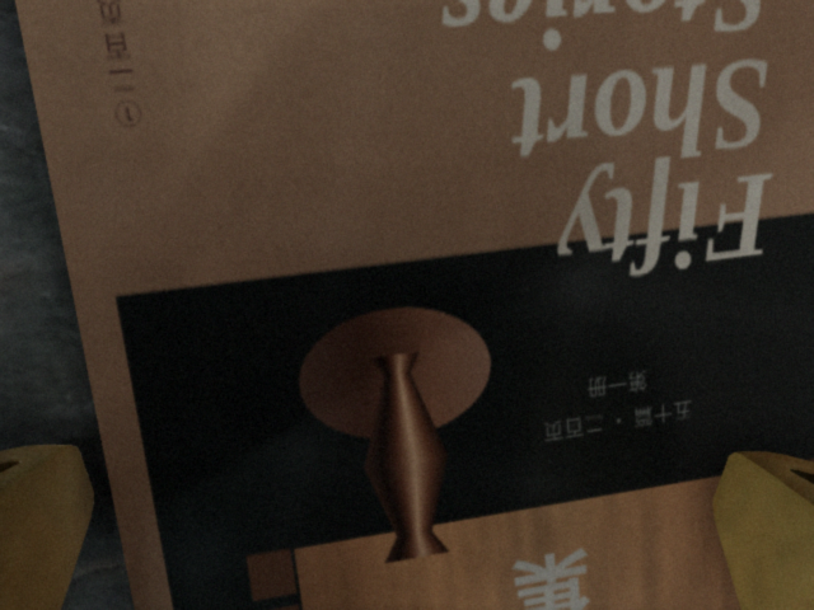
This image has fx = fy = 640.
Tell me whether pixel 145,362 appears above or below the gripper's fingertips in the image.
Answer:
Above
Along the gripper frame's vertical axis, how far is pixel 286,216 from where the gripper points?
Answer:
3.7 cm up
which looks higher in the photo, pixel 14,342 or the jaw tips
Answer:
Pixel 14,342
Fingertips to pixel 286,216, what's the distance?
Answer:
4.3 cm
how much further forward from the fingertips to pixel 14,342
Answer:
1.1 cm
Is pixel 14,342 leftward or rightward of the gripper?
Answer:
Left
